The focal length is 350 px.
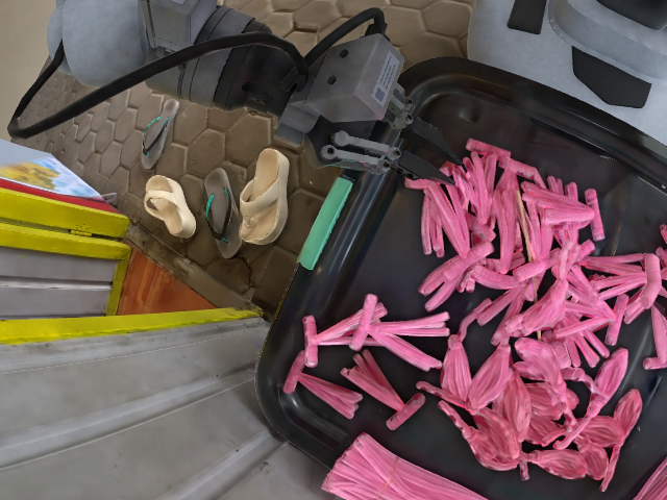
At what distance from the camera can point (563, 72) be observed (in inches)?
16.36

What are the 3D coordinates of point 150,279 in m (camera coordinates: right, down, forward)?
(-0.565, 0.092, 0.966)

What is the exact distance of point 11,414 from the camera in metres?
0.18

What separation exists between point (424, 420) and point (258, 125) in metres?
0.84

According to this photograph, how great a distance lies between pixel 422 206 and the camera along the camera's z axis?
1.138ft

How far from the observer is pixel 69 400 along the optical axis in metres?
0.25

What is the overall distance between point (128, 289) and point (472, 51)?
3.782 feet

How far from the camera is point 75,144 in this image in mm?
1303

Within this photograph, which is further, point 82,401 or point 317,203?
point 317,203

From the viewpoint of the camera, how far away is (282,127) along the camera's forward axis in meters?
0.23

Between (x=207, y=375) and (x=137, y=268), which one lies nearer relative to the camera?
(x=207, y=375)

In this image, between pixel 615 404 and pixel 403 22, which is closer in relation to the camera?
pixel 615 404

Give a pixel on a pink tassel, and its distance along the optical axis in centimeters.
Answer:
(366, 374), 33.3 centimeters

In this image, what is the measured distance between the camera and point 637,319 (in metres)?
0.25

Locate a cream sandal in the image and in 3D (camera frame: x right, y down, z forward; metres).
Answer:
(179, 225), at (-0.440, -0.070, 0.923)

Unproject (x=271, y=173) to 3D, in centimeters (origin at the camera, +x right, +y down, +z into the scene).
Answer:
(-15.5, -19.1, 84.1)

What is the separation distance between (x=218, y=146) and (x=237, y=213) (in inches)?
9.25

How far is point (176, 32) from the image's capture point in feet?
0.48

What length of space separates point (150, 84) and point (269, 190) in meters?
0.60
